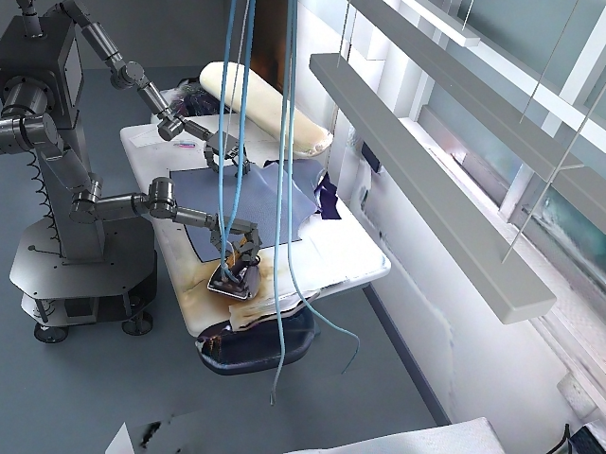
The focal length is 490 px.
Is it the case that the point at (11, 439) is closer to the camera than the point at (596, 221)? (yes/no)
no
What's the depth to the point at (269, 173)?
about 6.7 ft
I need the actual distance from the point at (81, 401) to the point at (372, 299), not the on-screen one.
about 4.7 ft
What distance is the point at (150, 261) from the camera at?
about 6.9 ft
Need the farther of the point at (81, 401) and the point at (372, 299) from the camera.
the point at (372, 299)
